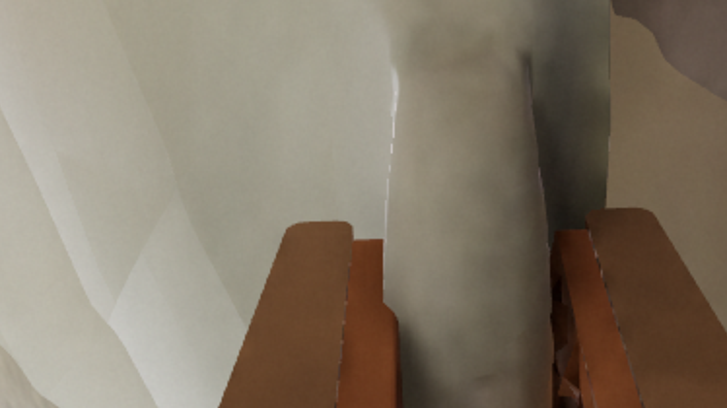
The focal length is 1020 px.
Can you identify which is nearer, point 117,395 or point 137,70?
point 137,70

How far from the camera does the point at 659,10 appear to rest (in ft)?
0.292

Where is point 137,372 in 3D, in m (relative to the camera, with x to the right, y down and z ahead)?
(-0.047, 0.035, 0.214)

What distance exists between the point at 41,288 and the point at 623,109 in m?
0.185

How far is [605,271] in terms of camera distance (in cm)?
5.9

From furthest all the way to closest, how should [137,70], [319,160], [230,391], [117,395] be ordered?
1. [117,395]
2. [137,70]
3. [319,160]
4. [230,391]

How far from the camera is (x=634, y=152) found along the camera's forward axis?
3.86 inches

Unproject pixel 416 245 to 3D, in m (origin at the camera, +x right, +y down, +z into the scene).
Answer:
(0.003, 0.002, 0.055)

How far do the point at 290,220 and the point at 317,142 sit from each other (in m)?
0.014

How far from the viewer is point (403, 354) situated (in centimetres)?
5.7

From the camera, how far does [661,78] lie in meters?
0.092

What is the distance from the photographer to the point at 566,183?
0.065m

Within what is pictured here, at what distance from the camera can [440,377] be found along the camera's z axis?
0.055 metres

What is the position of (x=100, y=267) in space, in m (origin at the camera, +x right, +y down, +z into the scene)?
(-0.047, 0.011, 0.184)

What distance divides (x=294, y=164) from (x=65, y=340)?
0.573 feet

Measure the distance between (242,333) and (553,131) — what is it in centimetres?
6.7

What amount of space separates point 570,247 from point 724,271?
0.038 metres

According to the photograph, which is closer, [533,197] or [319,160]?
[533,197]

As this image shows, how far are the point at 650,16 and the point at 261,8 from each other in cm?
3.5

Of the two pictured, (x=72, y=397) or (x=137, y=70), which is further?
(x=72, y=397)

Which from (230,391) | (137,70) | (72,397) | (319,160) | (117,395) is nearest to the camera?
(230,391)

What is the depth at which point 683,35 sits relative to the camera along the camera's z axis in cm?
8.8

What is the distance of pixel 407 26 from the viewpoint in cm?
6.2
